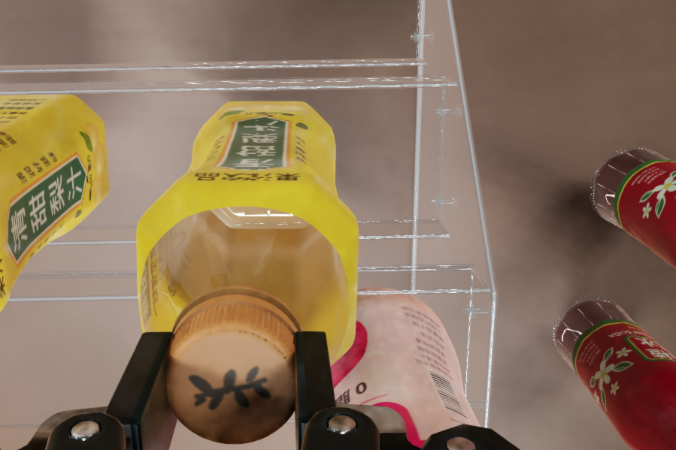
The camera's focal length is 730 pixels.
Report fingertip-to-red bottle at 627,372 range.
Distance is 305 mm.
